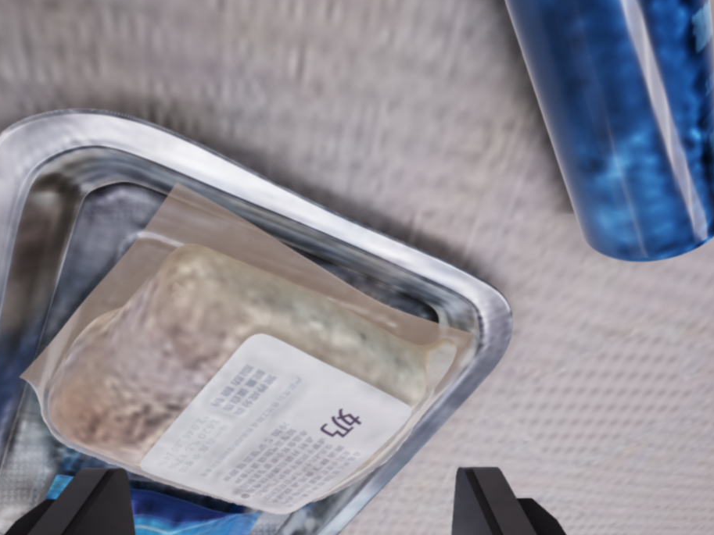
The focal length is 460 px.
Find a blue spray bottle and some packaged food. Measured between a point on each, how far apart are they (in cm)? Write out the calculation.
Blue spray bottle: at (659, 144), depth ~ 11.8 cm
Packaged food: at (188, 346), depth ~ 13.1 cm
Offset in the image plane ~ 13.6 cm
Depth offset = 13.1 - 11.8 = 1.3 cm
Distance = sqrt(offset in the image plane**2 + depth offset**2) = sqrt(13.6**2 + 1.3**2) = 13.7 cm
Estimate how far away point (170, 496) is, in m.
0.233
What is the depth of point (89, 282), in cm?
16.2
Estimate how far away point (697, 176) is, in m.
0.124
